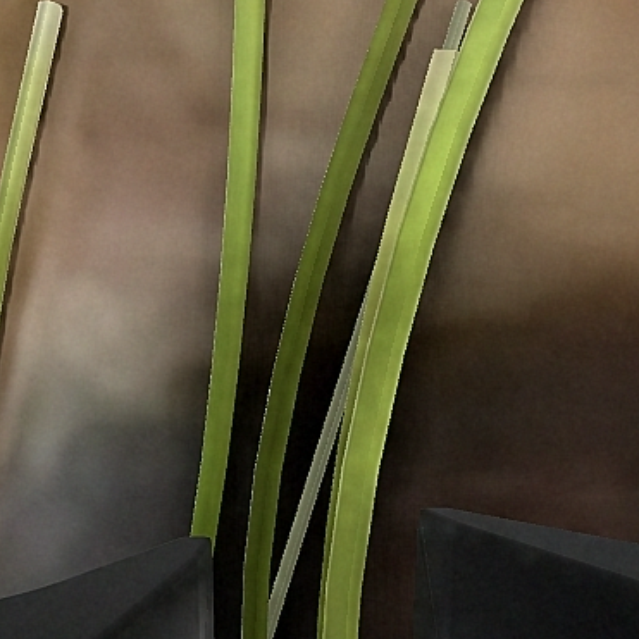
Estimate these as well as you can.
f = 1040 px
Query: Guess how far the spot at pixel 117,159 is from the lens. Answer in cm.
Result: 10.7 cm
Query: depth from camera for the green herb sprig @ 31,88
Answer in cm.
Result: 10.5 cm
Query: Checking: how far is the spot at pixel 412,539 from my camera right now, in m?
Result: 0.101 m
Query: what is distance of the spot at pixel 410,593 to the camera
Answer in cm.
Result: 10.0 cm
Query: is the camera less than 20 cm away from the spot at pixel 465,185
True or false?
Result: true
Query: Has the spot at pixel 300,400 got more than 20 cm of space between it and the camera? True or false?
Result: false
